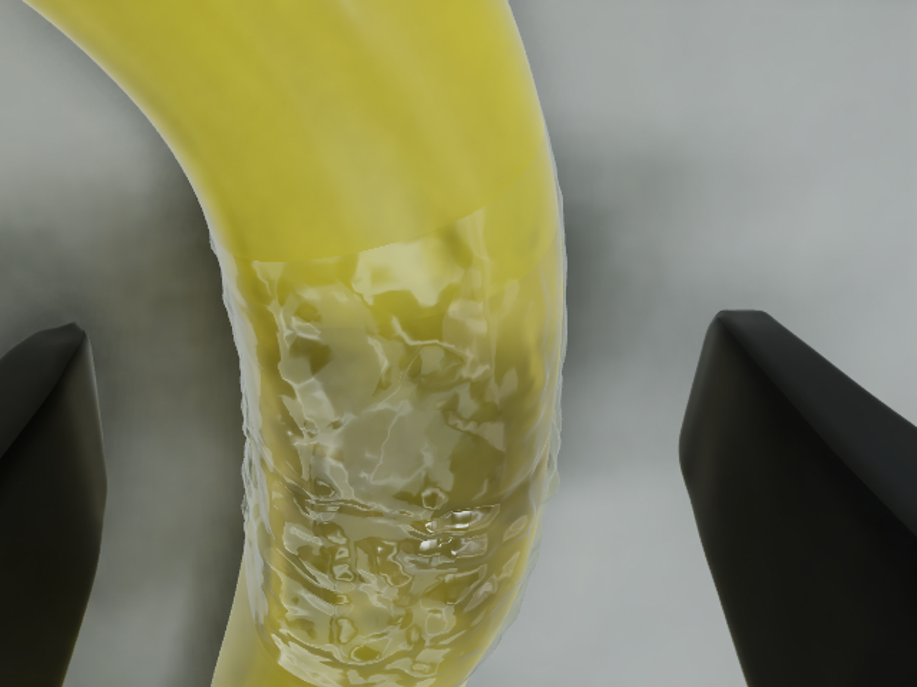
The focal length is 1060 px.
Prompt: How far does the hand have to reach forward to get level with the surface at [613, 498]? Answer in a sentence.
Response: For the fingertips to be even with the surface at [613, 498], the arm must advance 0.029 m.

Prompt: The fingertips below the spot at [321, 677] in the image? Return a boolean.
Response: False.

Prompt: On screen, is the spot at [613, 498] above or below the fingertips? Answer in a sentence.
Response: In the frame, the spot at [613, 498] is below the fingertips.

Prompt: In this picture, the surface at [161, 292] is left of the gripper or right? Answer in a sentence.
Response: To reach the surface at [161, 292], the hand has to go left.

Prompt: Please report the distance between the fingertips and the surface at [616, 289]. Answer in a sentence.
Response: The distance from the fingertips to the surface at [616, 289] is 0.042 m.

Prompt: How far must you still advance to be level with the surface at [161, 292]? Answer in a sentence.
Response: Depth-wise, along the approach, the surface at [161, 292] lies in front of the fingers by 0.014 m.

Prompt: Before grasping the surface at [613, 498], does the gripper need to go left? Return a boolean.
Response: False

